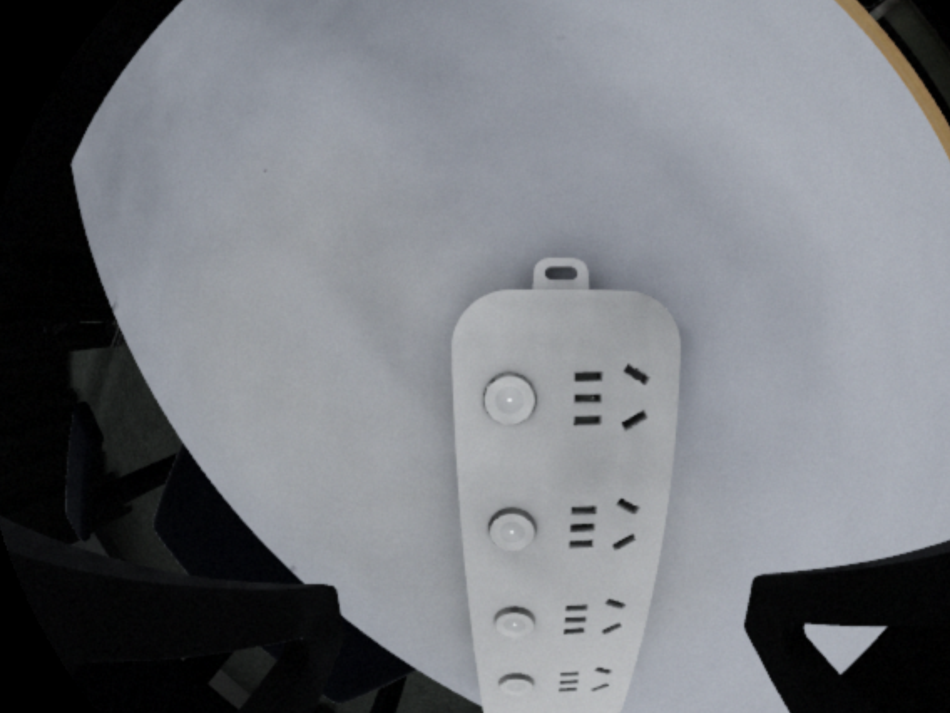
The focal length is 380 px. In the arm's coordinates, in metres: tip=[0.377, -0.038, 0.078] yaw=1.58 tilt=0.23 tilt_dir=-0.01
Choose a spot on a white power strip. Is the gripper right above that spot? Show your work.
White power strip: pixel (589, 568)
Where the gripper would land: (541, 519)
Gap right in the image ≈ 0.017 m
Gap up in the image ≈ -0.020 m
Image right, in the arm's axes = (cos(yaw), sin(yaw)) = (cos(1.58), sin(1.58)) = (-0.009, 1.000)
Image up, in the arm's axes = (-sin(yaw), cos(yaw)) = (-1.000, -0.009)
Move = gap right × image right + gap up × image up = 0.017 × (-0.009, 1.000) + (-0.020) × (-1.000, -0.009) = (0.020, 0.017) m
Target = tip + move = (0.377, -0.038) + (0.020, 0.017) = (0.397, -0.021) m
Length of the move = √(0.020² + 0.017²) = 0.026 m
Lined up (within 0.02 m)? 0.026 ≥ 0.02, so no
